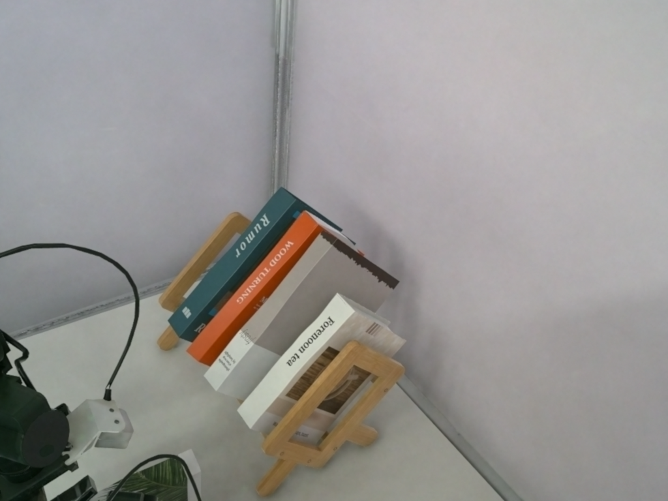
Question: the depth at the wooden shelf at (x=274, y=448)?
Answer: Roughly 3.7 feet.

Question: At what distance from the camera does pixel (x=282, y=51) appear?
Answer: Roughly 4.6 feet.

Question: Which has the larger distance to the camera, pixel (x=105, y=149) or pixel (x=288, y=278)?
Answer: Pixel (x=105, y=149).

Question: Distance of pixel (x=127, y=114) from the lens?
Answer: Roughly 4.4 feet.

